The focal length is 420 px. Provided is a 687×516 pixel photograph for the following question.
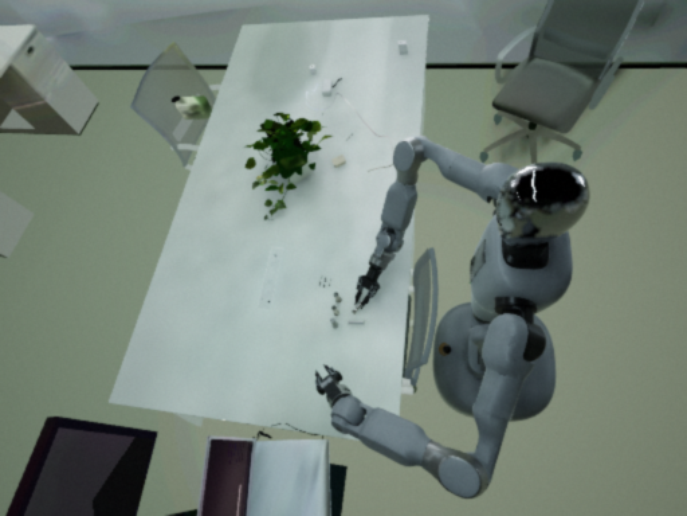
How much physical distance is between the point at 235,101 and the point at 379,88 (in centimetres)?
80.9

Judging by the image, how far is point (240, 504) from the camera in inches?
49.41

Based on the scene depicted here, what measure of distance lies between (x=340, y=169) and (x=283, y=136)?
0.334 metres

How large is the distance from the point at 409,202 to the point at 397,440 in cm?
76.7

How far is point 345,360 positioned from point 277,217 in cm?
75.7

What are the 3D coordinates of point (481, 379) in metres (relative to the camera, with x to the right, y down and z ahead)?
(0.637, 0.563, 1.961)

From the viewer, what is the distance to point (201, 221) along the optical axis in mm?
2046

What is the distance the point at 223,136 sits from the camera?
2278 mm

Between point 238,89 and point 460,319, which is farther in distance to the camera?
point 238,89

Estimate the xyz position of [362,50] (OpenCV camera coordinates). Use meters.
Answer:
(0.111, -1.180, 2.408)

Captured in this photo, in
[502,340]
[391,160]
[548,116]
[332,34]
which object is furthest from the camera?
[332,34]

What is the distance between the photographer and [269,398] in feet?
5.305

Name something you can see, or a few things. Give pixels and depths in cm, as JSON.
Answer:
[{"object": "flat rectangular strip", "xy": [265, 292], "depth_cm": 181.7}, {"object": "chair", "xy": [558, 100], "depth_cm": 234.2}, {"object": "potted plant", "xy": [293, 156], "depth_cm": 191.8}]

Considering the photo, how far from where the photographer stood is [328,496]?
130.0 centimetres

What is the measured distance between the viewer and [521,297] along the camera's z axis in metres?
1.044

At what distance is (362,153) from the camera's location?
2074mm

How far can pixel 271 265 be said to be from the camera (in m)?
1.873

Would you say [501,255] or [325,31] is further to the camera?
[325,31]
